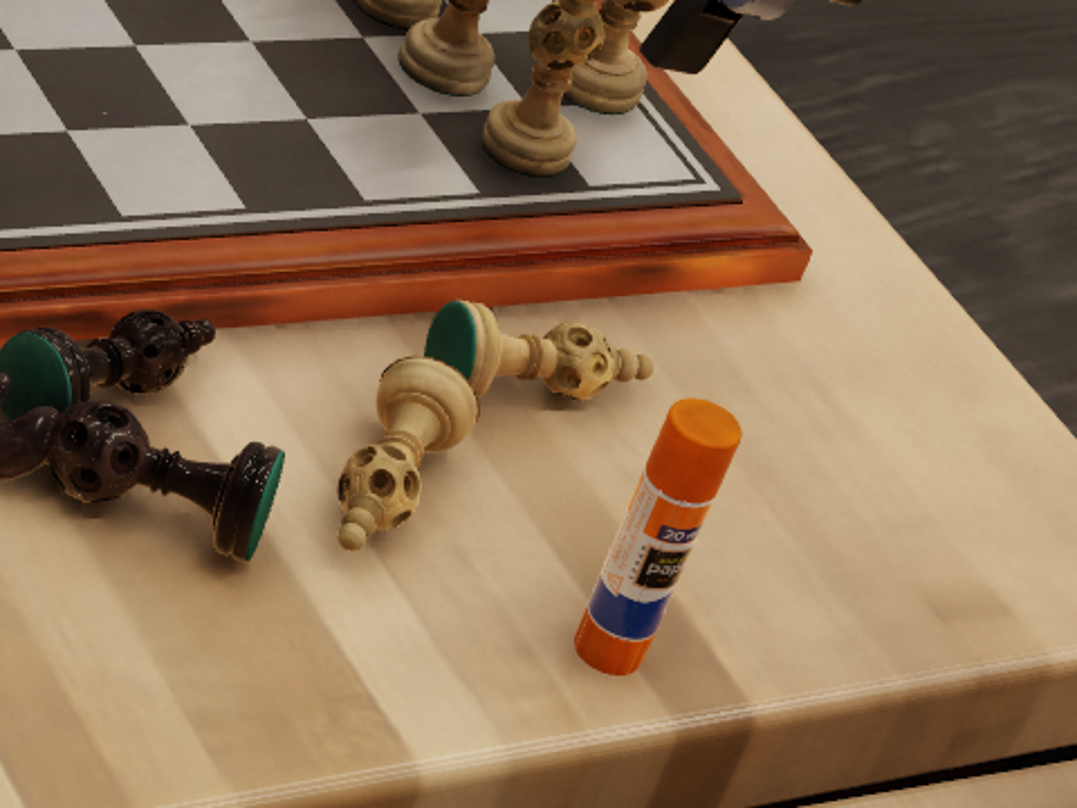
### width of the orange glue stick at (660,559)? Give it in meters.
Approximately 0.020m.

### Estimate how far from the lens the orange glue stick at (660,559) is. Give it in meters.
The camera is 0.935m from the orange glue stick at (660,559).

